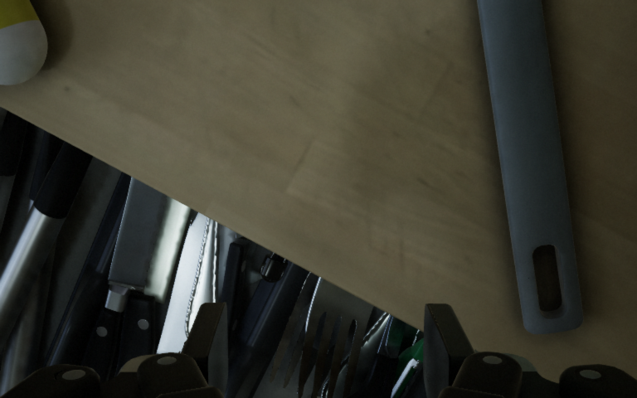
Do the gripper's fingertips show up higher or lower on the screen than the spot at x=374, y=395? higher
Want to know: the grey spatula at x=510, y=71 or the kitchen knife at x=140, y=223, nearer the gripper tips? the grey spatula
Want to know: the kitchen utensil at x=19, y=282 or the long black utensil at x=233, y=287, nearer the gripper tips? the long black utensil
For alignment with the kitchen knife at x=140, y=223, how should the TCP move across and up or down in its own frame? 111 mm left, then 33 mm down
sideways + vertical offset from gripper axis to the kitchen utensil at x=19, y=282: 180 mm left, then 64 mm down
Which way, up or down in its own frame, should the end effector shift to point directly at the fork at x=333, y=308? down
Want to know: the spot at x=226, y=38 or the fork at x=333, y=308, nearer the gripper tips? the spot at x=226, y=38
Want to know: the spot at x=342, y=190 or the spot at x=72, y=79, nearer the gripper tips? the spot at x=342, y=190
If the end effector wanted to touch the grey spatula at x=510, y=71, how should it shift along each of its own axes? 62 mm right, then 67 mm up, then 65 mm forward
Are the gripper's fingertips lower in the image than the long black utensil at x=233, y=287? yes
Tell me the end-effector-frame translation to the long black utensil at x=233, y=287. 54 mm left, then 70 mm down, then 249 mm forward
